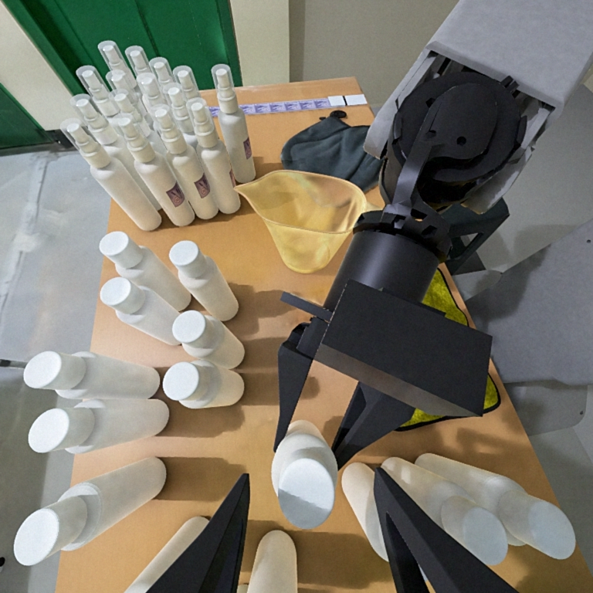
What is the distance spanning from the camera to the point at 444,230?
0.414 ft

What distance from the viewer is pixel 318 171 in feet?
1.378

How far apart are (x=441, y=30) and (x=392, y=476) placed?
0.343 m

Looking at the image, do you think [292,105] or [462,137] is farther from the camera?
[292,105]

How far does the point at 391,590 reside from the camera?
22.6 centimetres

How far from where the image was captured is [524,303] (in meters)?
0.379

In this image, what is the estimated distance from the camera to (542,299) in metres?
0.352

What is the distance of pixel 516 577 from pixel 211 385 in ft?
1.107

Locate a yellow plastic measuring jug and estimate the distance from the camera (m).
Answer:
(306, 223), 0.360 m

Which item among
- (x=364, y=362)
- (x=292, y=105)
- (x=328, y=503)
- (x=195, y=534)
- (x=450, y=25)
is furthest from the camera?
(x=292, y=105)

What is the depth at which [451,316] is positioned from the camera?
0.308 metres

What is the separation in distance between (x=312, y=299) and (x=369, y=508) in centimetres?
22.2

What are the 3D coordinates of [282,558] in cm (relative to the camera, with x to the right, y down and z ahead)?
(-1.1, 21.3, 19.9)

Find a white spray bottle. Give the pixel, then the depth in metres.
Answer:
(98, 158), 0.274 metres

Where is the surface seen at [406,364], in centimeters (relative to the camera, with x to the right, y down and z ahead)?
(2.9, 1.8, 6.3)

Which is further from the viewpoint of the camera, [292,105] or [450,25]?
[292,105]

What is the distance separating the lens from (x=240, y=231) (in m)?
0.383

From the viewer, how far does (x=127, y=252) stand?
0.218 meters

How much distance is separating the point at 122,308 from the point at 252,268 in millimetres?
180
